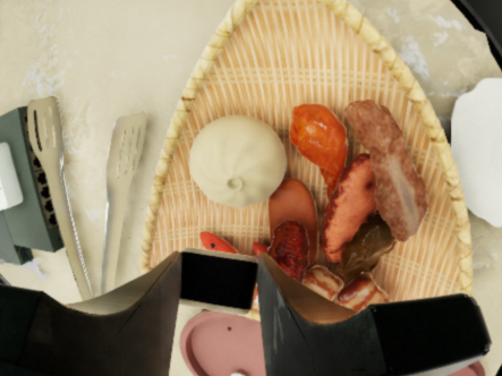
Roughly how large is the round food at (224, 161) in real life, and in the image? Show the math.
Physical size ≈ 5.6 cm
Endpoints: (189, 161), (286, 161)
Apparent size = 286 - 189 = 97 px
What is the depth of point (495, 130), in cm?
14.0
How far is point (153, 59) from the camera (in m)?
0.22
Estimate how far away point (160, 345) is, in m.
0.10
